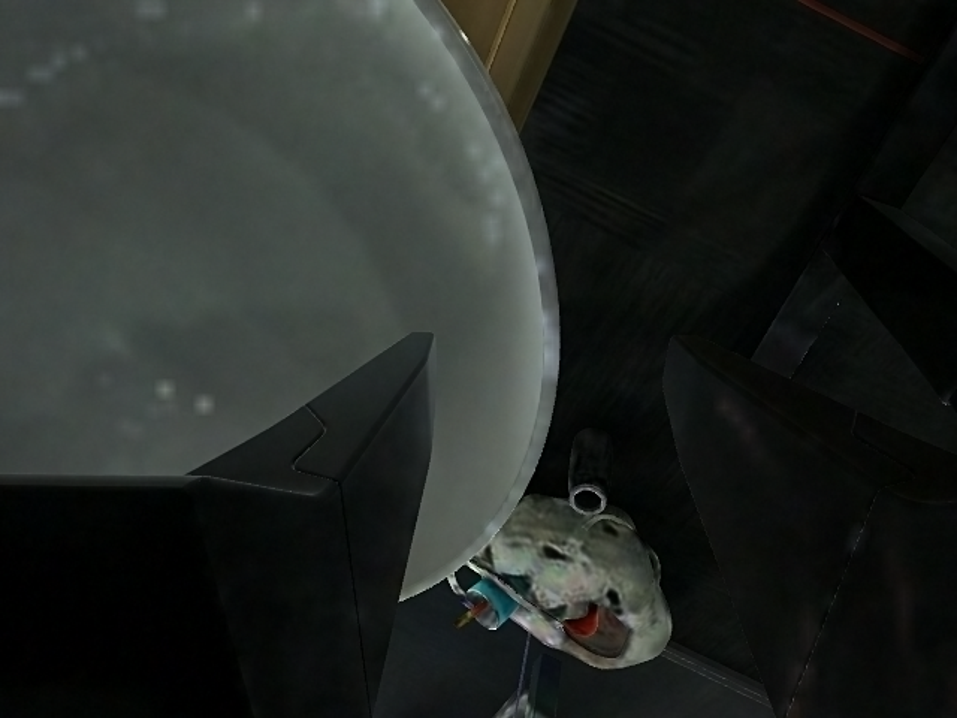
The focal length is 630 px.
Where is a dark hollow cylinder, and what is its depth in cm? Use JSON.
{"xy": [594, 483], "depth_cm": 104.1}
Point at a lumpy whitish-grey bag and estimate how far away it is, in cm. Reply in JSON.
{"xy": [559, 573], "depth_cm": 115.5}
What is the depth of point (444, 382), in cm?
17.6
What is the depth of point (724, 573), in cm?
8.7
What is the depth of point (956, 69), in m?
0.744
